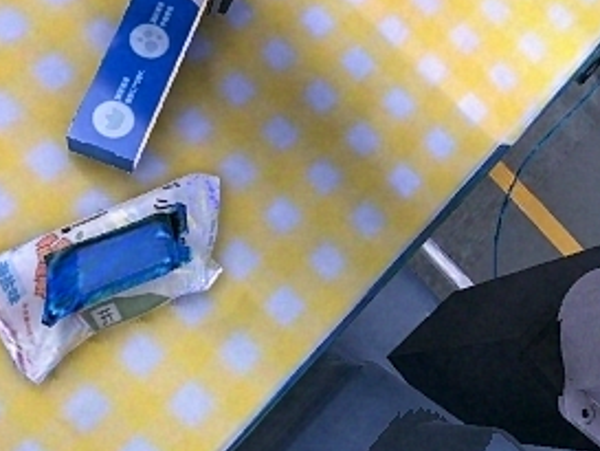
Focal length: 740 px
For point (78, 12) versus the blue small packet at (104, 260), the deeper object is point (78, 12).
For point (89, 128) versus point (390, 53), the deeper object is point (390, 53).
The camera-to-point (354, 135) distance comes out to 66.8 cm.
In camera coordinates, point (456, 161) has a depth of 68.5 cm.
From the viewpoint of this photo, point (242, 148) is 64.2 cm away.
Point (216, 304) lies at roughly 61.0 cm from the camera.
